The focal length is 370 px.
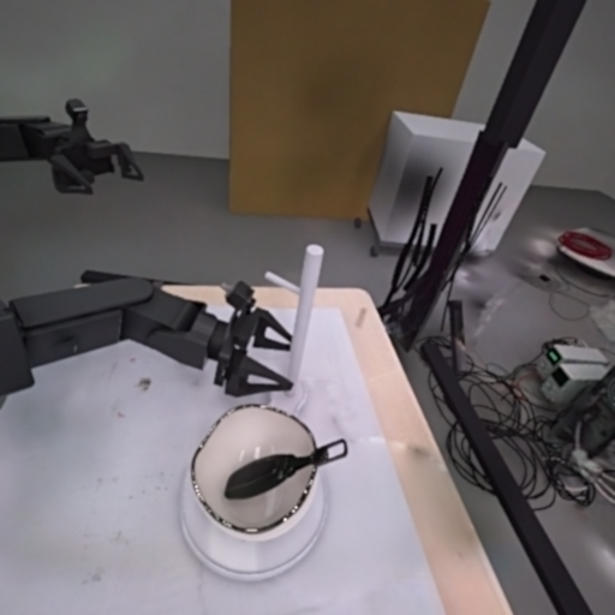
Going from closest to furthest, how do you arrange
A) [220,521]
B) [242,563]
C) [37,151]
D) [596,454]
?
1. [220,521]
2. [242,563]
3. [37,151]
4. [596,454]

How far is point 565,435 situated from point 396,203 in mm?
1425

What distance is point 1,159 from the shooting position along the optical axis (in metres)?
0.75

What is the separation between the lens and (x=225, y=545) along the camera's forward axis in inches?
15.49

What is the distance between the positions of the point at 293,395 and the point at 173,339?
0.19 meters

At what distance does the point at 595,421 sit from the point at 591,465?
18.1 centimetres

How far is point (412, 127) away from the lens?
2055 millimetres

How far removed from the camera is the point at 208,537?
39.7 cm

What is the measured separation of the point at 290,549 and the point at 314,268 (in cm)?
30.2

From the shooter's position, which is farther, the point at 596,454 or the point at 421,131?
the point at 421,131

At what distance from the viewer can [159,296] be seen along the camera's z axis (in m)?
0.51

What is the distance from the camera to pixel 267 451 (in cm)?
46.5

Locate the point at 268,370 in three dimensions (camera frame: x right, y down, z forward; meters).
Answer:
(-0.050, 0.081, 0.478)

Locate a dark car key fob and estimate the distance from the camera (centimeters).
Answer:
(256,473), 40.3 centimeters

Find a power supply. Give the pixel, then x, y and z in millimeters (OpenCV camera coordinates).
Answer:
(549, 364), at (1096, 258, 1693)

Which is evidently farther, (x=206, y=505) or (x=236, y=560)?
(x=236, y=560)

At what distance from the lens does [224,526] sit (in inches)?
13.84

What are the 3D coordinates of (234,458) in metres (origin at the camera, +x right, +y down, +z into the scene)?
(-0.088, 0.183, 0.453)

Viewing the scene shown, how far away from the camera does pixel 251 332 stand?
502mm
